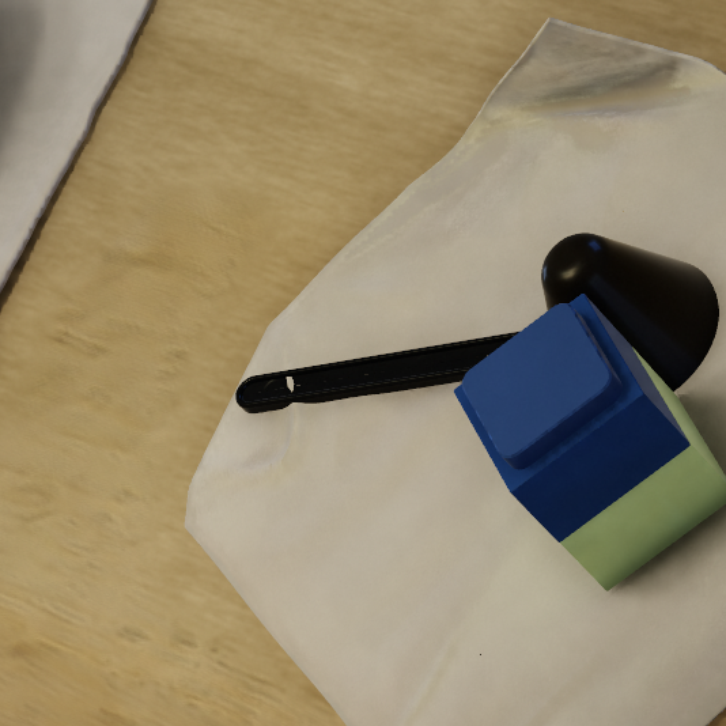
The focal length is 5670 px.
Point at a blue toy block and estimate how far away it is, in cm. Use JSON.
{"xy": [597, 427], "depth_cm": 107.6}
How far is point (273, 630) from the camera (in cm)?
114.9
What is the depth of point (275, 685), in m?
1.142
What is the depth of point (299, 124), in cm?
122.5
